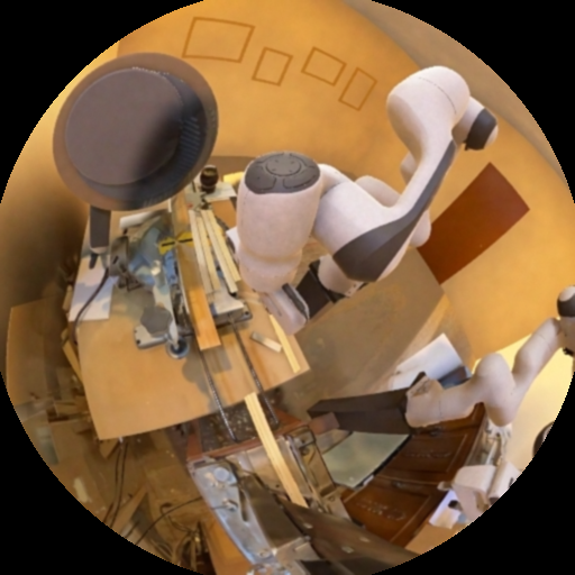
Tell me the distance from the viewpoint to the spot at column 391, row 447. Give it in centimetres.

approx. 75 centimeters

Tell me the distance from the viewpoint to the spot at column 423, row 118. Give it in centimetres.

approx. 16 centimeters

Tell me the distance from the viewpoint to the white card at column 88, row 285. Give it in centimetres.

approx. 43 centimeters

Tell me the distance from the viewpoint to the pale wood molding at column 262, row 419. Give it in centimetres.

approx. 32 centimeters

Tell me the distance from the viewpoint to the dark grey round machine at column 156, row 99. Give it in centimetres.

approx. 18 centimeters

